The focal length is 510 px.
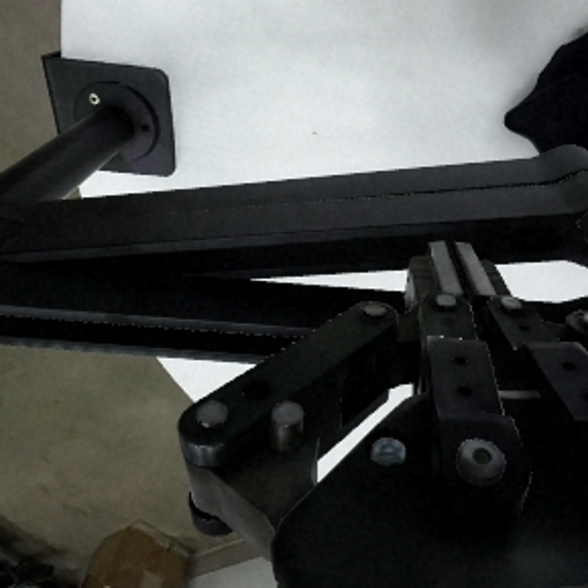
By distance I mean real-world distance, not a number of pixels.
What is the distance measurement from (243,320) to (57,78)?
292mm

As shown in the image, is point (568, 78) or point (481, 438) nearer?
point (481, 438)

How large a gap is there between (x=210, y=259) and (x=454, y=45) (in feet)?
0.792

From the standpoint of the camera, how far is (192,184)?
40.5cm

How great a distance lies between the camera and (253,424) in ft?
0.295

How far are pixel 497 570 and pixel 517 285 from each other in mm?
393

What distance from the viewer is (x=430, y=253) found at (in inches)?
6.11

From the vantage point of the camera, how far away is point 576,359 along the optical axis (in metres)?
0.095

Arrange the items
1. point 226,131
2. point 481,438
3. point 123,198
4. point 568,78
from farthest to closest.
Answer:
point 226,131 > point 568,78 > point 123,198 > point 481,438

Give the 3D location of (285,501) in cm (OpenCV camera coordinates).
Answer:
(-0.1, 3.3, 8.2)

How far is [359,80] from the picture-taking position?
0.344m

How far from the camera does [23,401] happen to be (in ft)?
5.563

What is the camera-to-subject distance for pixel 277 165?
1.271 feet

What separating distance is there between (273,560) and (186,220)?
0.138 meters

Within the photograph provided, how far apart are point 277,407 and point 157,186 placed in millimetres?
349

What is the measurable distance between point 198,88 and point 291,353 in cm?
30.6

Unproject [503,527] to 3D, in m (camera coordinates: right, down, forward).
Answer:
(0.029, 0.032, 0.068)

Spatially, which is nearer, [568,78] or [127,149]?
[568,78]

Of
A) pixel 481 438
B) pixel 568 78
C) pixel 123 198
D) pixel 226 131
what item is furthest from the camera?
pixel 226 131

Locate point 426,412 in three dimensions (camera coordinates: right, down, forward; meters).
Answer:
(0.025, 0.022, 0.093)

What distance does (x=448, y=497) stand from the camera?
0.070 m

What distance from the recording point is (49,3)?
1.003 metres
